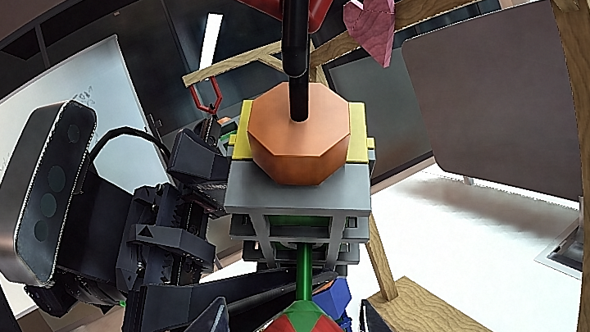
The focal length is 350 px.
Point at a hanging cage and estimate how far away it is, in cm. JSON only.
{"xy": [303, 145], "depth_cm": 7.9}
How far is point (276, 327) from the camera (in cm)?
9.4
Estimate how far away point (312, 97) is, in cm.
8.6
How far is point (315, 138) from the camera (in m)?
0.080
